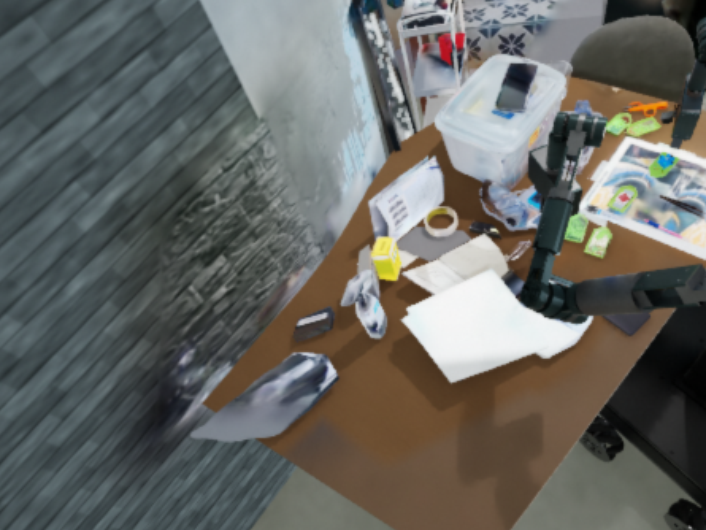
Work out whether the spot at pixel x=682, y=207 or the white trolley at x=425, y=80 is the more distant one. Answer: the white trolley at x=425, y=80
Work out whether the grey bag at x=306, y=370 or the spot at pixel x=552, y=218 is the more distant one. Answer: the grey bag at x=306, y=370
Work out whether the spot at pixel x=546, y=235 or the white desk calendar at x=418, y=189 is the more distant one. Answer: the white desk calendar at x=418, y=189
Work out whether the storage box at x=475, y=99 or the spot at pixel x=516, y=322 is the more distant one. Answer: the storage box at x=475, y=99
